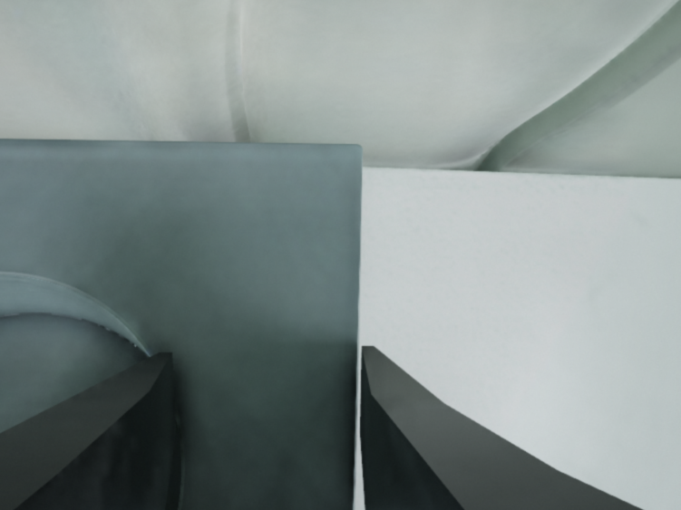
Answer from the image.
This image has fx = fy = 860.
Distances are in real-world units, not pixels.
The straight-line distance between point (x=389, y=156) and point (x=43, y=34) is 0.10 metres.
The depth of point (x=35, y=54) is 0.21 metres.
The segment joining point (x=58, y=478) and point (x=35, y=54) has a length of 0.17 metres.
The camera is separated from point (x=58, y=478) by 0.06 metres.
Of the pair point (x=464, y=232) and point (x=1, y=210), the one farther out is point (x=464, y=232).
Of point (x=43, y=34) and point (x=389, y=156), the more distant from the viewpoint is point (x=389, y=156).
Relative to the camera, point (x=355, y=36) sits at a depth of 0.20 metres.
